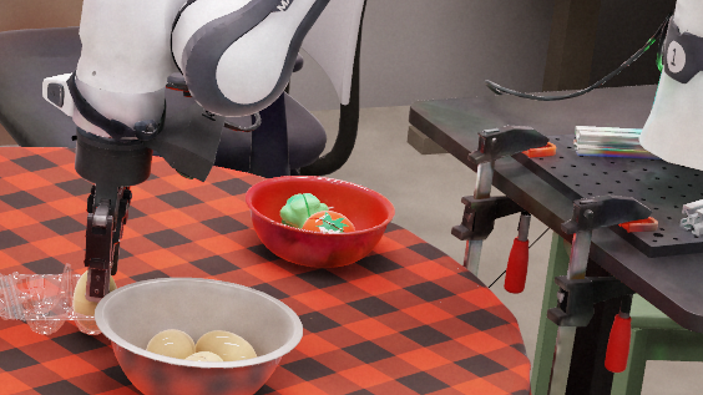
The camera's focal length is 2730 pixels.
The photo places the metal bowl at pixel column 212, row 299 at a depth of 2.7 metres.
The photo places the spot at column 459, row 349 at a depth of 2.8 metres.
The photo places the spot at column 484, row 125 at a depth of 3.1 metres.
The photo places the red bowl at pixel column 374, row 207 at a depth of 3.0 metres.
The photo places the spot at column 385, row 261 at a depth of 3.0 metres.
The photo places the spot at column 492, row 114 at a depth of 3.1 metres.
